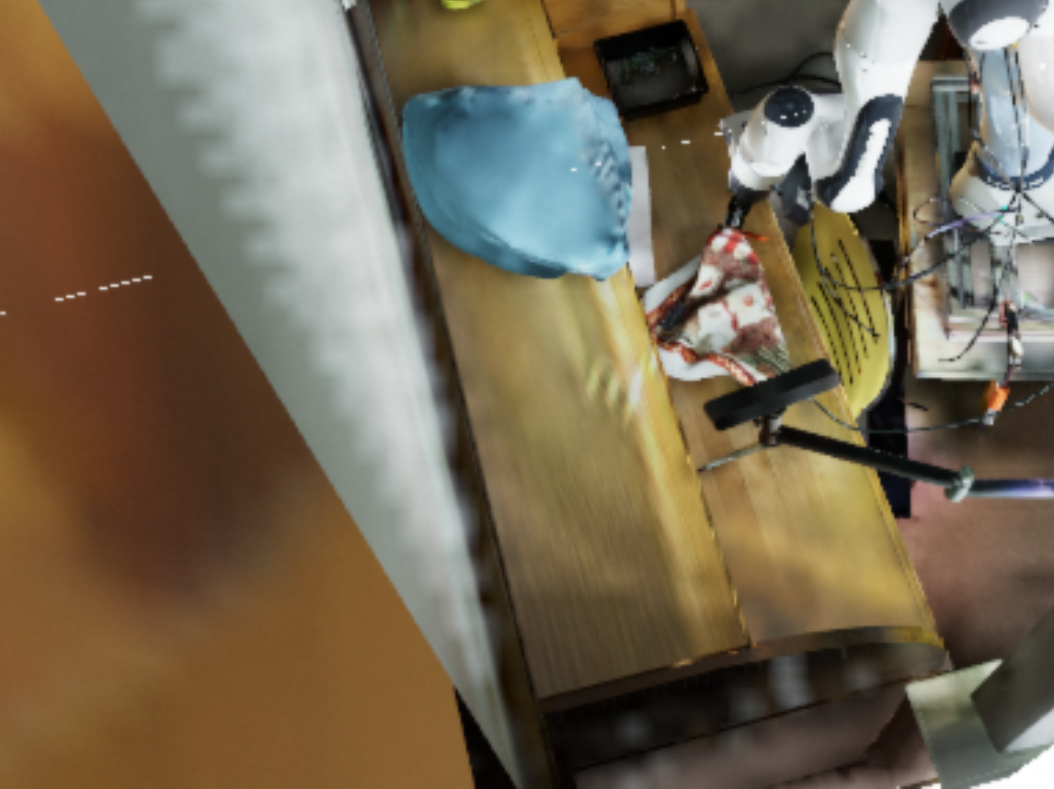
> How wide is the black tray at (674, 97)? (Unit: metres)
About 0.17 m.
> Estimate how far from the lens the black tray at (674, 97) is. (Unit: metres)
About 2.36 m.
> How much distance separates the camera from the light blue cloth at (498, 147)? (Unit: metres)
About 1.77 m.
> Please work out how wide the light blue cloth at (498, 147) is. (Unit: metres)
About 0.30 m.
